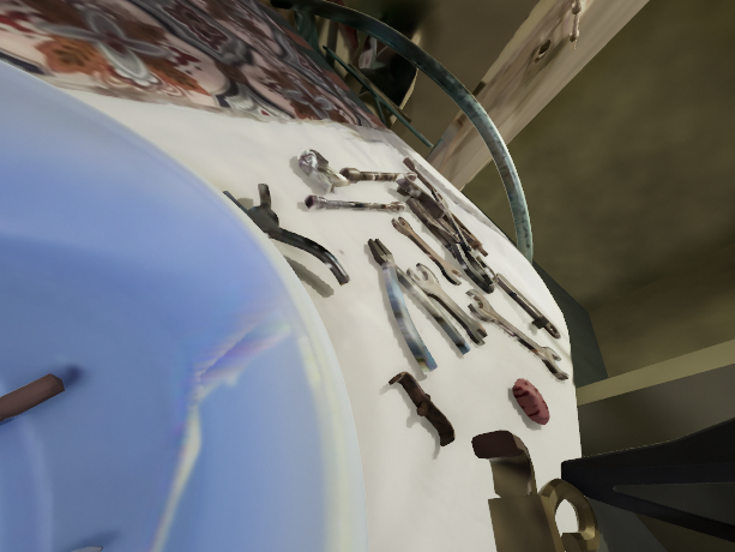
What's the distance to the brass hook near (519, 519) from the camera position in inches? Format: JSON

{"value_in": 2.7}

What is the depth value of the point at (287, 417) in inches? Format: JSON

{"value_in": 4.2}

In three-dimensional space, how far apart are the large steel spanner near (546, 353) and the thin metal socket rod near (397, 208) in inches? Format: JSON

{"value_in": 12.7}

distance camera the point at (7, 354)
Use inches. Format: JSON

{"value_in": 4.6}

